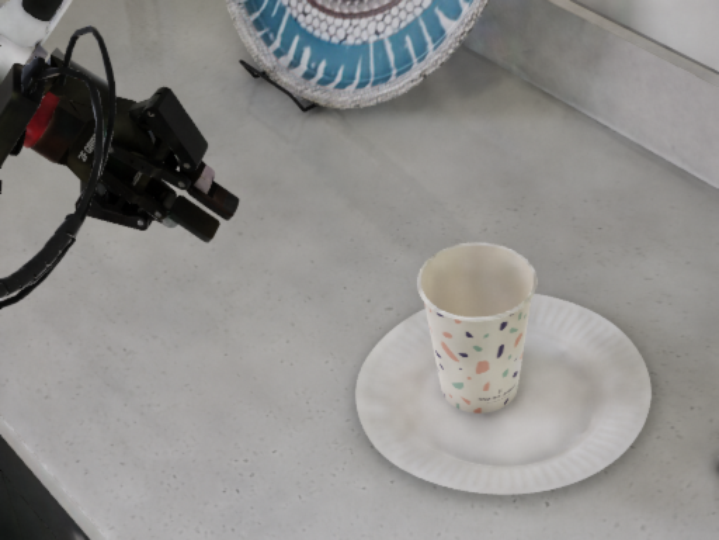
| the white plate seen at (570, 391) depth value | 1.1 meters |
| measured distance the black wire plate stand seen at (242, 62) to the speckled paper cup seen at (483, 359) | 0.5 meters |
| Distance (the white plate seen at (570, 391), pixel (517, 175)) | 0.3 meters |
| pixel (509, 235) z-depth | 1.3 meters |
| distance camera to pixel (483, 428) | 1.1 meters |
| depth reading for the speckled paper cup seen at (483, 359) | 1.1 meters |
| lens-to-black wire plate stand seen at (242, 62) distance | 1.5 meters |
